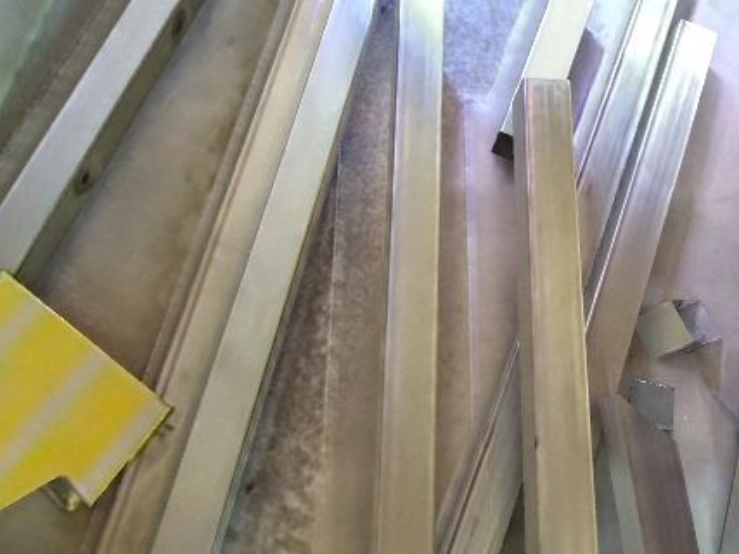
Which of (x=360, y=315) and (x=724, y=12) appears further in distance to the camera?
(x=724, y=12)

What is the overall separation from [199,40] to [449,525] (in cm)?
62.1

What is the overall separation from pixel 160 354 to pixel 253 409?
0.131 m

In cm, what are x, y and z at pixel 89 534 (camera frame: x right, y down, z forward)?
(-26.4, 24.2, 63.2)

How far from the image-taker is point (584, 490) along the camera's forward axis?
57.4 cm

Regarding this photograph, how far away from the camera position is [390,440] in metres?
0.593

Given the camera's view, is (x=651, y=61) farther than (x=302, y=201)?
Yes

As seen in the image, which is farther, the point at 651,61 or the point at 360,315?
the point at 651,61

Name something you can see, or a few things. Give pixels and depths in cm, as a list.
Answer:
- metal stud (663,502): 57.6 cm
- steel tube (75,172): 69.8 cm

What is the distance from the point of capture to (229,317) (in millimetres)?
656

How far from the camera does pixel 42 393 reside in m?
0.630

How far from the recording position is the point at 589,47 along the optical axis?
0.840 metres

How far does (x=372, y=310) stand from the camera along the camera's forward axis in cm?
71.6

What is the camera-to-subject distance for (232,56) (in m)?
0.813

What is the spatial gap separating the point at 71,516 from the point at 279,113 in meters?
0.467

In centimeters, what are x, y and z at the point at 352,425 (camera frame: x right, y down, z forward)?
(-1.7, 14.8, 67.6)

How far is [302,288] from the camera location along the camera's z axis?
2.365ft

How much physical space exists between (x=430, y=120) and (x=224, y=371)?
0.326m
